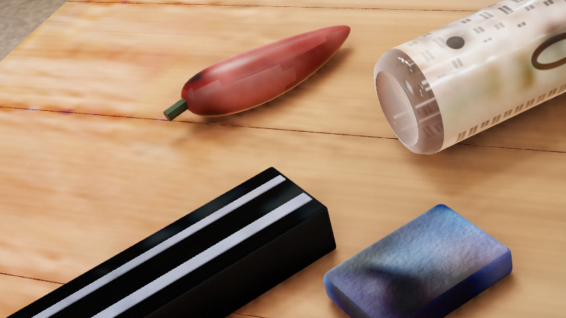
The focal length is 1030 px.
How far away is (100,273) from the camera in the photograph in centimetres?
53.3

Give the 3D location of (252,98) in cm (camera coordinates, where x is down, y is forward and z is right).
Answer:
(-3.9, 67.1, -2.0)

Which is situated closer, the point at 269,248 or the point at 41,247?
the point at 269,248

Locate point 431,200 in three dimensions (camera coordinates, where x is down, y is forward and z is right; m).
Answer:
(0.023, 0.570, 0.082)

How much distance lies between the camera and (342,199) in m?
0.588

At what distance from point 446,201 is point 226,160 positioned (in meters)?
0.148

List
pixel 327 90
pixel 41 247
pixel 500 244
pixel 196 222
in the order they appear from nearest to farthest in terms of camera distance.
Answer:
pixel 500 244 → pixel 196 222 → pixel 41 247 → pixel 327 90

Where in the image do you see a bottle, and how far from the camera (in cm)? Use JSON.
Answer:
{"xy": [449, 102], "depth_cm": 56.5}

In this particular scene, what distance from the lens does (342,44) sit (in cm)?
72.9

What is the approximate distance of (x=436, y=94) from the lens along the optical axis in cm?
56.2

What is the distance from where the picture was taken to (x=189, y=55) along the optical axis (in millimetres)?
764

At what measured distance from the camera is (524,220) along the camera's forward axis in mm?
541

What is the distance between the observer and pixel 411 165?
0.600 metres

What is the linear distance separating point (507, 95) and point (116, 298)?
0.243 m

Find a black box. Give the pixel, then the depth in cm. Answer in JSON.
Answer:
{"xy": [146, 283], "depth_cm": 51.8}

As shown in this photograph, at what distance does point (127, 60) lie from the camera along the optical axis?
0.778 metres

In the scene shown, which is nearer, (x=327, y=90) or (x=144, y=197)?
(x=144, y=197)

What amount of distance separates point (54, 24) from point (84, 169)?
228 mm

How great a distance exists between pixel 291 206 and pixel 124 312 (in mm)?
103
